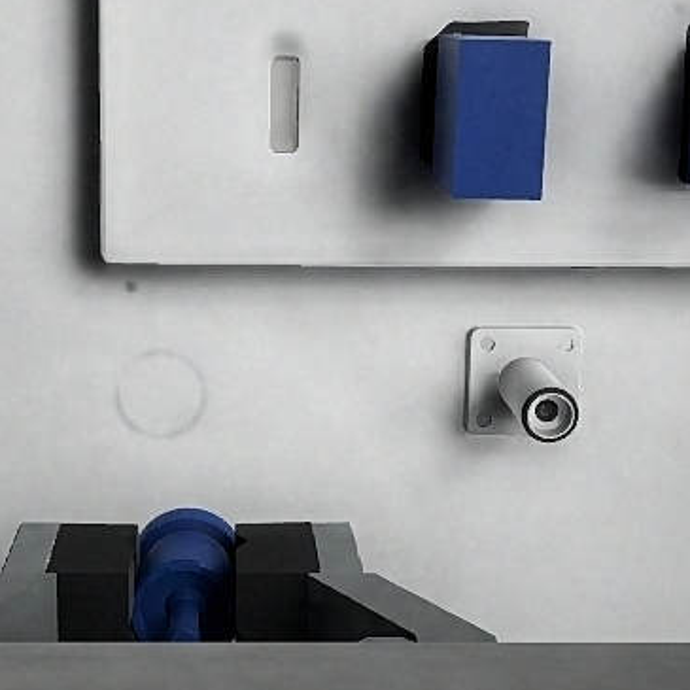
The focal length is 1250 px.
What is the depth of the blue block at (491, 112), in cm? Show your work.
Actual size ≈ 2.2 cm
Opposite edges: (487, 198), (495, 35)
Size in pixels = √((495 − 487)² + (198 − 35)²) = 163 px
Distance from the camera = focal length × actual size / size in pixels = 1250 × 2.2 / 163 = 16.9 cm
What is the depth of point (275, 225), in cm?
18.5
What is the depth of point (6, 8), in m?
0.189
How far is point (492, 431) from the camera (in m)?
0.198
